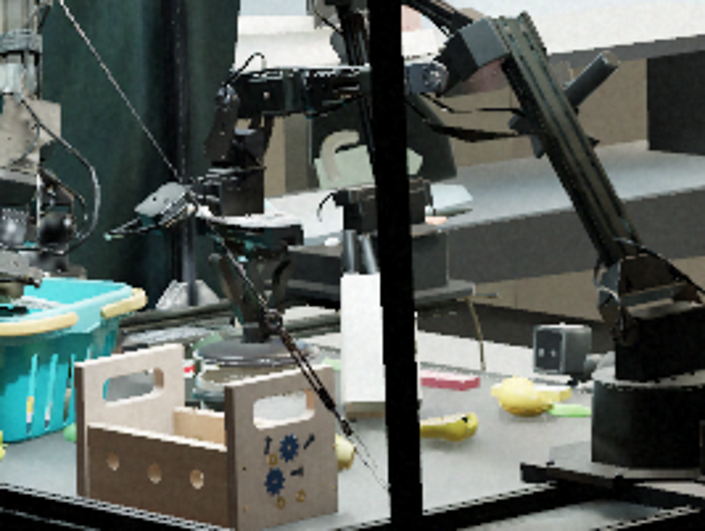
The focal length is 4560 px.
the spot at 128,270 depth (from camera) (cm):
508
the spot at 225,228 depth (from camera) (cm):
439
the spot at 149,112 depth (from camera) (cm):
506
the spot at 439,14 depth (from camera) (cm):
501
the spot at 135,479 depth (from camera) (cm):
403
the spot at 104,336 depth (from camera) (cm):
447
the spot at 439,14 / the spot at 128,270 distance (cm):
45
